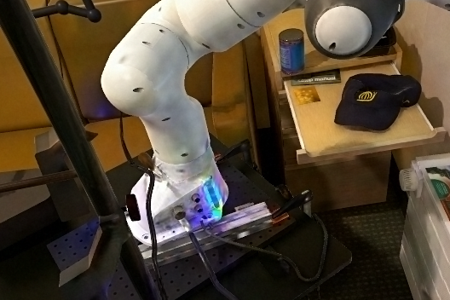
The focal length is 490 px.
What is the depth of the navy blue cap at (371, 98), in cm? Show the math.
Real span ≈ 19.5 cm
Edge pixels: (341, 94), (411, 105)
Span in pixels = √((411 − 341)² + (105 − 94)²) = 71 px
Distance from the camera = focal length × real span ÷ span in pixels = 490 × 19.5 ÷ 71 = 134.6 cm
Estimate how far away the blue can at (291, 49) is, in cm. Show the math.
Real span ≈ 13.4 cm
Edge pixels: (291, 28), (292, 74)
Span in pixels = √((292 − 291)² + (74 − 28)²) = 46 px
Distance from the camera = focal length × real span ÷ span in pixels = 490 × 13.4 ÷ 46 = 142.7 cm
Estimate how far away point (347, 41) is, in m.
0.600
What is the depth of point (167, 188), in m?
0.932
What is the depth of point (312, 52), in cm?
156.9
